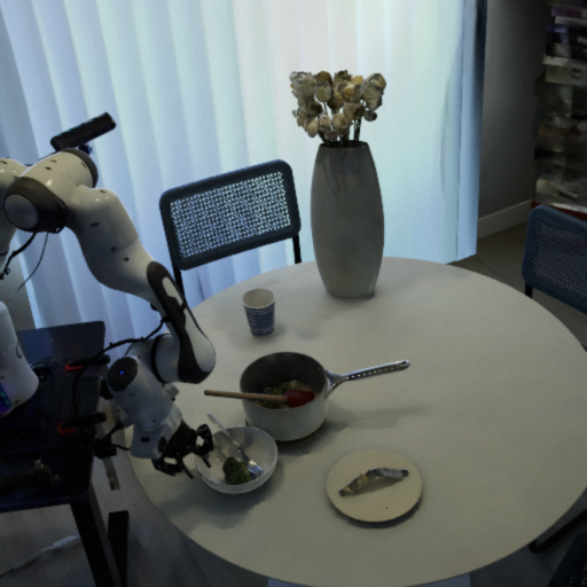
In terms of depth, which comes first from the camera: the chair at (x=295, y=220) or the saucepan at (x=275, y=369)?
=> the saucepan
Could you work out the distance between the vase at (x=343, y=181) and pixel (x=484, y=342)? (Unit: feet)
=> 1.8ft
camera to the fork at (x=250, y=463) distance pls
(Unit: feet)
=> 6.7ft
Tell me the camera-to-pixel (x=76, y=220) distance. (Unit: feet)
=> 5.6ft
